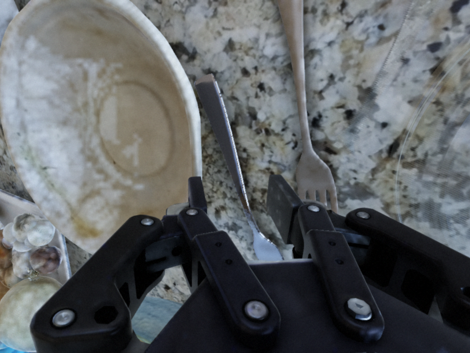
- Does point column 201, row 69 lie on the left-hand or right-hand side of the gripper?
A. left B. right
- A
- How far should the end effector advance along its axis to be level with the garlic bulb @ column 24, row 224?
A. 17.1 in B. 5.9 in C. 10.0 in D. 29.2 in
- B
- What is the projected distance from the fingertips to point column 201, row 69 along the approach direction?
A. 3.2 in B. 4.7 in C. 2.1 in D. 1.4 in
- A
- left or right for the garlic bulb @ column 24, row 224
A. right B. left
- B
